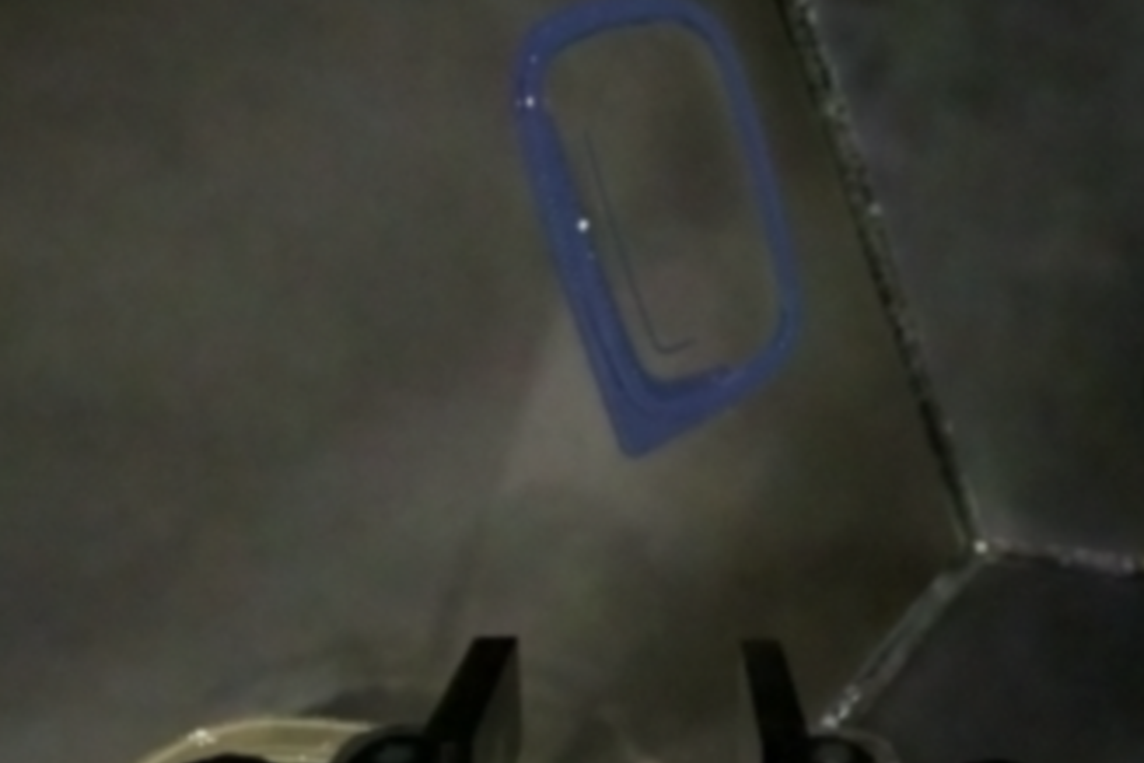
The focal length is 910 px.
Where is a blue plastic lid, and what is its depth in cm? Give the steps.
Location: (617, 362)
Endpoints: (591, 0), (727, 407)
Size in the image = √((727 - 591)² + (407 - 0)²) = 429 px
Actual size ≈ 15.8 cm
Distance from the camera = focal length · actual size / size in the image = 910 · 15.8 / 429 = 33.5 cm
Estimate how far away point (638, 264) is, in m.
0.357
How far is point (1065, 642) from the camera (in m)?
0.436
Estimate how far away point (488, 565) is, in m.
0.327
